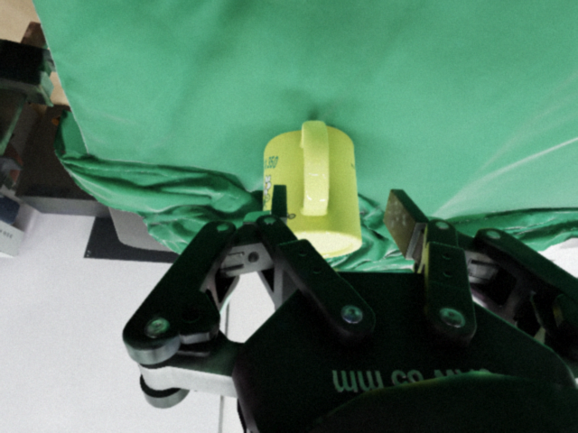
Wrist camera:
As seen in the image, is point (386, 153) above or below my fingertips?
above

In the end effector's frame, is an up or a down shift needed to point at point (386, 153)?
down

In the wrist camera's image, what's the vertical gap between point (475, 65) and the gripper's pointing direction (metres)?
up: 0.066 metres

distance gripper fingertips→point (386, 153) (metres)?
about 0.145 metres

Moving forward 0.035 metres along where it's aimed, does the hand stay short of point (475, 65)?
yes

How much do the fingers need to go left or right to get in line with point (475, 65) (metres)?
right: 0.097 metres

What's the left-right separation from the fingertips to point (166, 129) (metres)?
left: 0.125 metres

